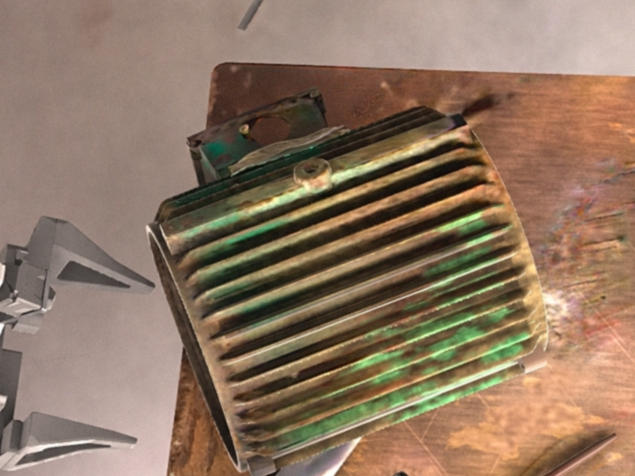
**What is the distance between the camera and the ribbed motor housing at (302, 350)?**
Roughly 1.21 m

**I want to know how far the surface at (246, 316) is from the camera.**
Roughly 1.20 m

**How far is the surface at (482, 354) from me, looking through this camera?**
Roughly 1.24 m

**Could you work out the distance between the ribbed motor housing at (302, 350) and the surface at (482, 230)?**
Roughly 0.13 m

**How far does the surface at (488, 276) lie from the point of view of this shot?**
Roughly 1.23 m

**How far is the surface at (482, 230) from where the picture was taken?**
Roughly 1.22 m

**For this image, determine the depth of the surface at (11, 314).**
Roughly 1.16 m

